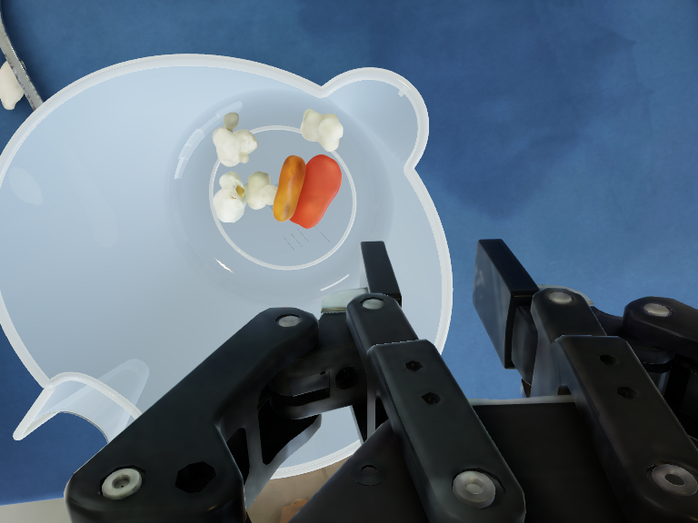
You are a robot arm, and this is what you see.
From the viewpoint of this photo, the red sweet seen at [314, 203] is 266 mm away.
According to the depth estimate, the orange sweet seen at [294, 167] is 252 mm from the camera.
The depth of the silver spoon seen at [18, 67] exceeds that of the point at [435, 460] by 176 mm.
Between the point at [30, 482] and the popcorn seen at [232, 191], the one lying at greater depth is the point at [30, 482].
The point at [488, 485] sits 71 mm from the camera.
